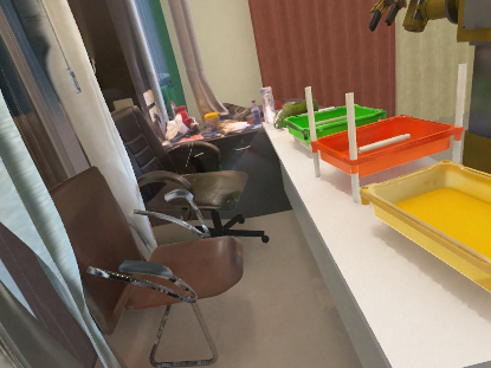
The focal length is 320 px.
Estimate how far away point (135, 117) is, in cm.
205.0
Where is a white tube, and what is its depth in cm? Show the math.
Pixel: (460, 75)
Endpoints: (458, 127), (462, 63)
Size in the image = sqrt((462 - 458)^2 + (127 - 63)^2) = 64 px
Real size ≈ 20.7 cm
Depth = focal length * real size / size in the image = 320 * 20.7 / 64 = 103.5 cm
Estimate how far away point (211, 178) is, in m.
2.108
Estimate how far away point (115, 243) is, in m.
1.422
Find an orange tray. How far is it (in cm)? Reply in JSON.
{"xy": [422, 141], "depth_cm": 107.0}
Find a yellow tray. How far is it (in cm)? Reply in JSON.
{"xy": [482, 227], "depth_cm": 75.7}
